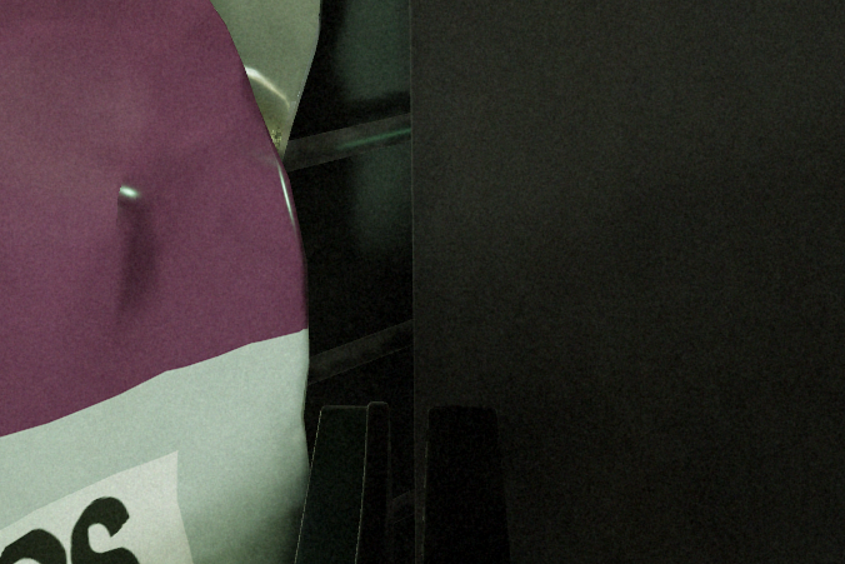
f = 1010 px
| the surface at (326, 251) horizontal offset from tool tip | Left by 14 millimetres. |
